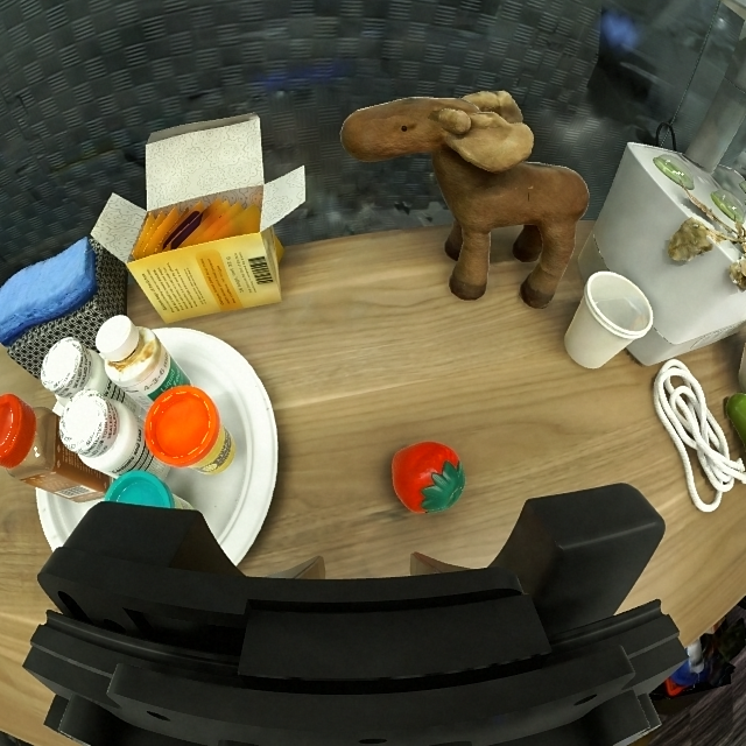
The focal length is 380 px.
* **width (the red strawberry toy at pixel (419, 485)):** 4 cm
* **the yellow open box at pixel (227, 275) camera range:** 27 cm
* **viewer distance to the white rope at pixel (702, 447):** 23 cm
